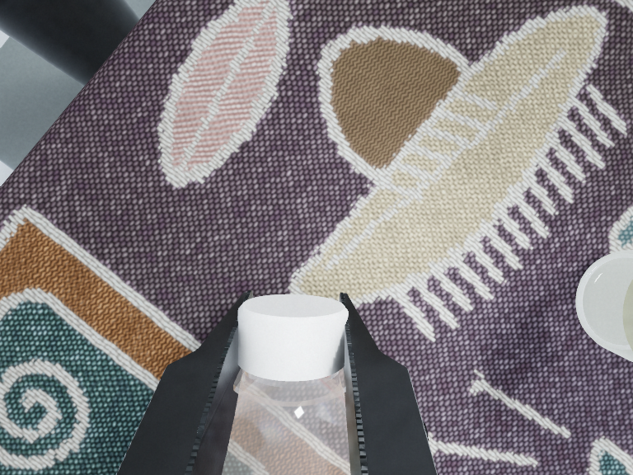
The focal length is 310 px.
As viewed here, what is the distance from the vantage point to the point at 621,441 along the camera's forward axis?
0.559 ft

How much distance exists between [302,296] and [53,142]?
160mm

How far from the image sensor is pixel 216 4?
0.536ft

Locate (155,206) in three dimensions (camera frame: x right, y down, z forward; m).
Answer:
(-0.085, -0.016, 0.163)

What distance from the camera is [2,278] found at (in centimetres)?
16.1

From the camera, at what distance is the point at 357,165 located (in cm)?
16.6

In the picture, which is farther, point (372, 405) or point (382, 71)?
point (382, 71)

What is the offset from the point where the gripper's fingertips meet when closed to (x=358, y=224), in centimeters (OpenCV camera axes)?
(3.0, -2.7, 6.1)

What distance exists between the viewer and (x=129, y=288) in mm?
162

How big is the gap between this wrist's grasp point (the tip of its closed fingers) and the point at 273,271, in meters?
0.061

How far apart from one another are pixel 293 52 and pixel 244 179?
0.073 meters

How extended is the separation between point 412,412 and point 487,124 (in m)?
0.161

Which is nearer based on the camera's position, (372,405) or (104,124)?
(372,405)

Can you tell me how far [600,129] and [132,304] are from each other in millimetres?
270

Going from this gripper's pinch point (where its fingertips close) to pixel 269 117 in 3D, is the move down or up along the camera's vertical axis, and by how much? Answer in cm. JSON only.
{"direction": "up", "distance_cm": 8.4}

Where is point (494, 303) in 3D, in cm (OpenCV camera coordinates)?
(9.7, 3.6, 16.9)

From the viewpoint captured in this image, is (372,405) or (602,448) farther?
(602,448)

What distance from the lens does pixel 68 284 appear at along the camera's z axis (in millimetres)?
162

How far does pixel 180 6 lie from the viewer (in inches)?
6.41

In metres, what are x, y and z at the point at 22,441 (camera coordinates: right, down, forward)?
(-0.152, 0.106, 0.160)

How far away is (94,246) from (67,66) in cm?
36.3

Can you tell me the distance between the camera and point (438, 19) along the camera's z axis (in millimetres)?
166

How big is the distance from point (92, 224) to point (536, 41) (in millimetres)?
256

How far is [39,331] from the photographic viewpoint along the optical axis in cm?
16.1

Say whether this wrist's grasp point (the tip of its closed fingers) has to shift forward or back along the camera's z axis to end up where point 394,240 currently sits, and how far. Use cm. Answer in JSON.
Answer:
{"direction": "forward", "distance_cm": 6.2}
